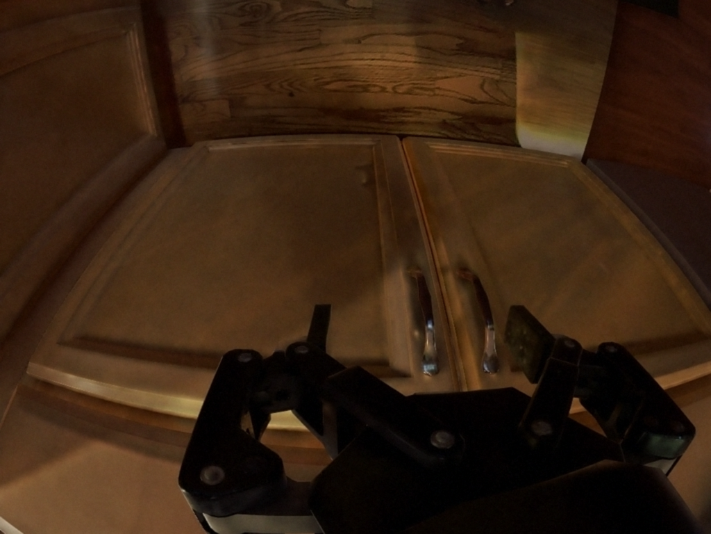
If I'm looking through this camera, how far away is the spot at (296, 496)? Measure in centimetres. Approximately 6.3 centimetres.
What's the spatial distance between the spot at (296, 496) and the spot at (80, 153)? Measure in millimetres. They're about 568 millimetres apart.
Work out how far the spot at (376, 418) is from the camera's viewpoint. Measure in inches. The spot at (376, 418) sits about 2.9 inches away.
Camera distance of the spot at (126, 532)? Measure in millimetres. Looks like 142 millimetres.
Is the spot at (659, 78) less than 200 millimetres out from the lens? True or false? False.
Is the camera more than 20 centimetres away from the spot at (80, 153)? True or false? True.
